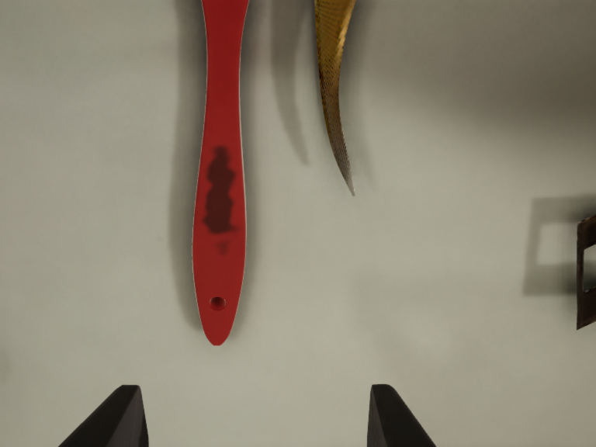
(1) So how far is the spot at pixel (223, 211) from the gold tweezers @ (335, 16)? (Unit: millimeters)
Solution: Roughly 51mm.
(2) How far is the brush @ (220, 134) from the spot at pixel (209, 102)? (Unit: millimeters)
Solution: Roughly 8mm.
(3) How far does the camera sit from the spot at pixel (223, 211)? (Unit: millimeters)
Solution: Roughly 163mm.
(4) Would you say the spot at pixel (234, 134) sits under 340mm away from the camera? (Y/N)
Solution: Y.
